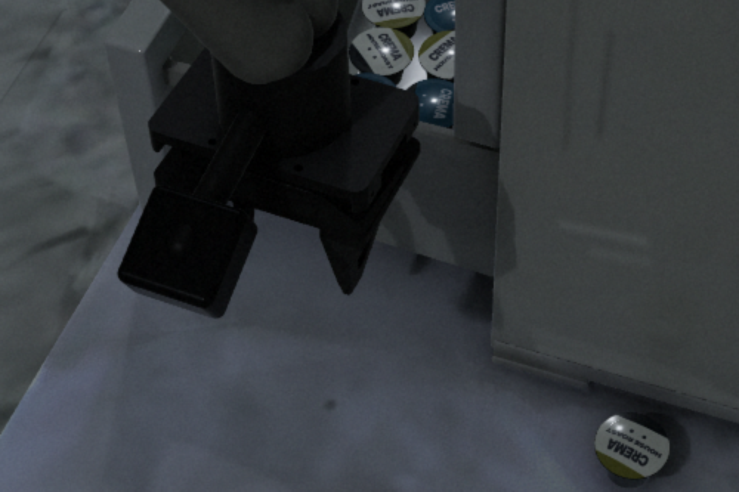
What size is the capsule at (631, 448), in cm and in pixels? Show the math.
True size ≈ 3.8 cm
Edge pixels: (604, 421), (656, 473)
Size in the image = √((656 − 604)² + (473 − 421)²) = 74 px
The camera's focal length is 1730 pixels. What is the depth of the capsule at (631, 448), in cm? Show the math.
Distance from the camera = focal length × true size ÷ size in the image = 1730 × 3.8 ÷ 74 = 88.8 cm
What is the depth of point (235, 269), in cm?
68.4
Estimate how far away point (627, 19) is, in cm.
72.6
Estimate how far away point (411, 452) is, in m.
0.921
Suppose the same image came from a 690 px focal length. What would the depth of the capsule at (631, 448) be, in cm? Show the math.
Distance from the camera = focal length × true size ÷ size in the image = 690 × 3.8 ÷ 74 = 35.4 cm
